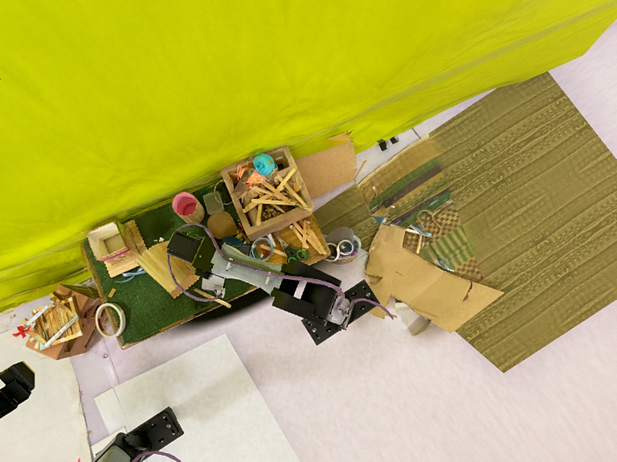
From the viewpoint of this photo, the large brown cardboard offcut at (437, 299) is 1.434 m away.
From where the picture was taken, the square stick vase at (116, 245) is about 1.173 m away.
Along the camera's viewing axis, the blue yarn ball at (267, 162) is 1.096 m out.
